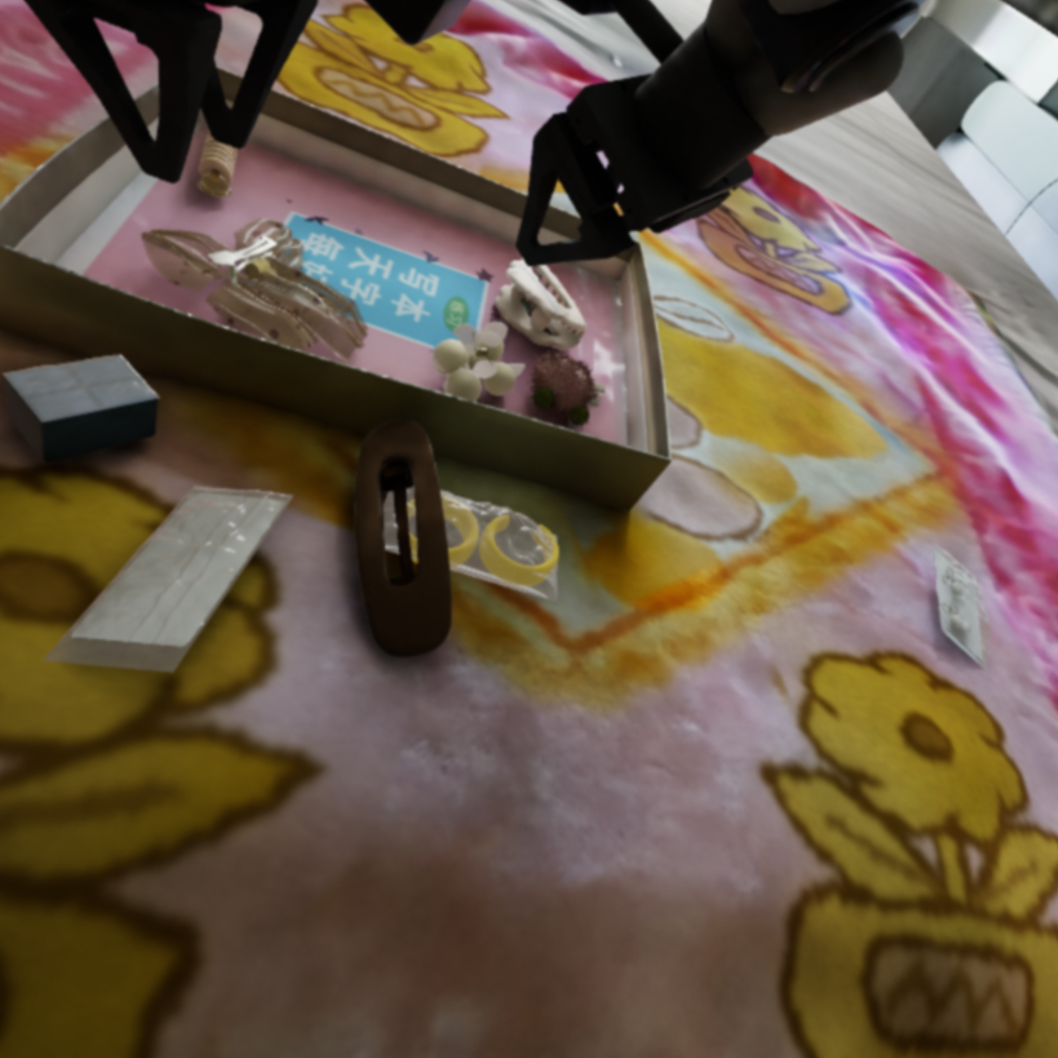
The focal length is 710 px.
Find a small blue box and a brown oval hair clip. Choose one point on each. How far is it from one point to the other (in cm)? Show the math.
Small blue box: at (108, 402), depth ≈ 26.7 cm
Brown oval hair clip: at (401, 612), depth ≈ 27.0 cm
Gap across the image ≈ 13.6 cm
Depth gap = 27.0 - 26.7 = 0.3 cm
Distance = sqrt(gap across the image^2 + depth gap^2) = sqrt(13.6^2 + 0.3^2) = 13.6 cm
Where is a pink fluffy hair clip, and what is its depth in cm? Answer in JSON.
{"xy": [567, 378], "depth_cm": 40.2}
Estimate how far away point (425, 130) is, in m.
0.584
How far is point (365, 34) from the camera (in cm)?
65.3
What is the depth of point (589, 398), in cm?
41.0
